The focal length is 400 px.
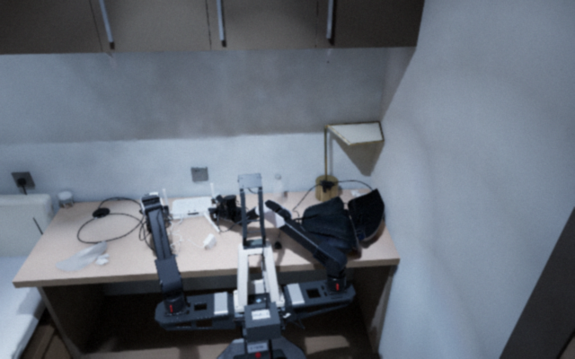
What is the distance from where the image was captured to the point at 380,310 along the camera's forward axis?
2023 mm

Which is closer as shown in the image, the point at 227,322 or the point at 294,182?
the point at 227,322

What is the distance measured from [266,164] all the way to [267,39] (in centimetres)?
80.2

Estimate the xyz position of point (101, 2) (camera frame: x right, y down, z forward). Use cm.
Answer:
(-61.1, -58.2, 129.7)

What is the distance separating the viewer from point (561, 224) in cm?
80.4

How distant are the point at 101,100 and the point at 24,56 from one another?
0.339 meters

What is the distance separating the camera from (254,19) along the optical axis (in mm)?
1382

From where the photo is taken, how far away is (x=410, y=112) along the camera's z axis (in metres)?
1.579

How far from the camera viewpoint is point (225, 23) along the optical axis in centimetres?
138.3

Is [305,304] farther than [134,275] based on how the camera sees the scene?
No

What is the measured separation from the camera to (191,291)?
2577 millimetres

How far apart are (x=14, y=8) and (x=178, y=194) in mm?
1116

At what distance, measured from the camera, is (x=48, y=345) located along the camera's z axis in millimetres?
1948

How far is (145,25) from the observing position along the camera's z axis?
136.6 cm

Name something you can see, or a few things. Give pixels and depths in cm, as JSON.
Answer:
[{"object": "curved pale sheet", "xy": [75, 261], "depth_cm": 173.9}, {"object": "brass desk lamp", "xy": [372, 135], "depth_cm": 192.2}, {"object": "clear water bottle", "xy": [280, 192], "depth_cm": 204.5}]

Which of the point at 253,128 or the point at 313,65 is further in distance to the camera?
the point at 253,128

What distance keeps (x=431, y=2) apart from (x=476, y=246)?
822 mm

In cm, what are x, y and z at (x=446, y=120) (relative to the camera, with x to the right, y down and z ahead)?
(51.2, -19.0, 127.8)
